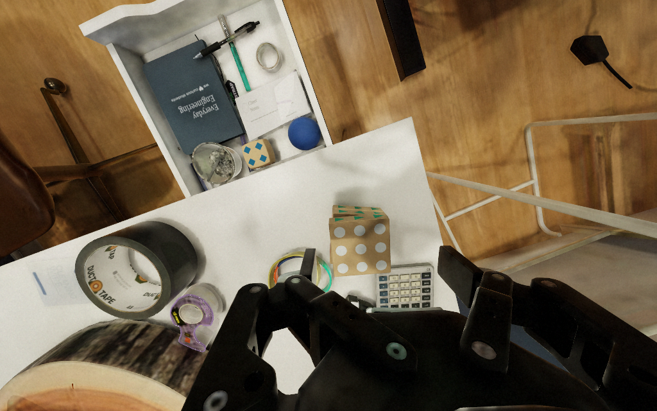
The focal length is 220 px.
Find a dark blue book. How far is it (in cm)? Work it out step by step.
Position in the image: (196, 99)
Edges: (163, 112), (223, 82)
Size in the image = √((223 − 163)² + (112 − 82)²) = 67 px
True size ≈ 13.5 cm
Distance from the camera = focal length × true size ÷ size in the image = 220 × 13.5 ÷ 67 = 44.3 cm
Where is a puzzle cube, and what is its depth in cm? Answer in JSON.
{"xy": [355, 237], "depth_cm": 20.5}
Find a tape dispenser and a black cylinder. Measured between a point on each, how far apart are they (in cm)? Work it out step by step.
Tape dispenser: pixel (191, 327), depth ≈ 27.1 cm
Black cylinder: pixel (125, 290), depth ≈ 25.7 cm
Difference across the image ≈ 8.5 cm
Depth difference = 27.1 − 25.7 = 1.4 cm
Straight-line distance = √(difference across the image² + depth difference²) = √(8.5² + 1.4²) = 8.6 cm
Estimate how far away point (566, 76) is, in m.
0.890
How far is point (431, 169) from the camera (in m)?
0.985
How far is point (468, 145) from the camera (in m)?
0.958
